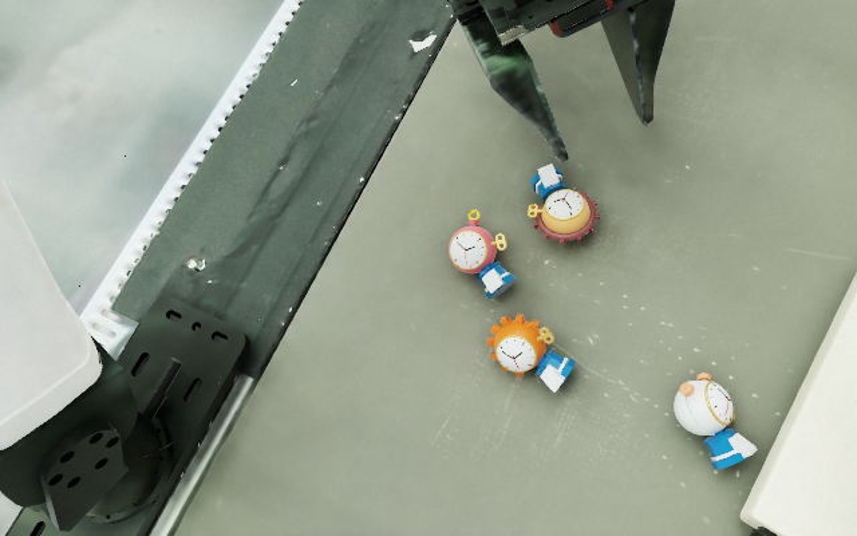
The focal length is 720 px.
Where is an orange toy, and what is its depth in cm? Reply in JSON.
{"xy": [528, 350], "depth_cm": 40.6}
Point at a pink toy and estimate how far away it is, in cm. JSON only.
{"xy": [481, 252], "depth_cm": 43.4}
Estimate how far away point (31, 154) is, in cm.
53.4
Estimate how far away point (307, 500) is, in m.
0.420
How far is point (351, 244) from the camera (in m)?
0.477
